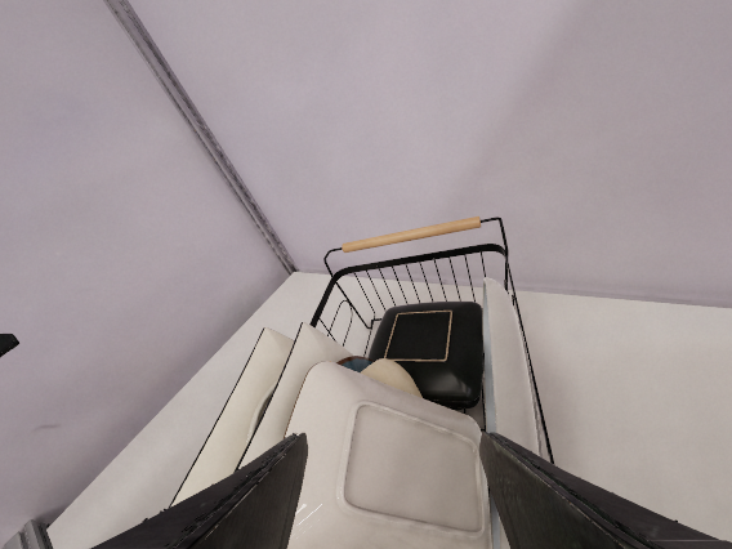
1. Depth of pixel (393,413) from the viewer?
29.0 cm
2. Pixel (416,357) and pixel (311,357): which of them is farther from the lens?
pixel (416,357)
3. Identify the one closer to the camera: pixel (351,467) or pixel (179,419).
pixel (351,467)
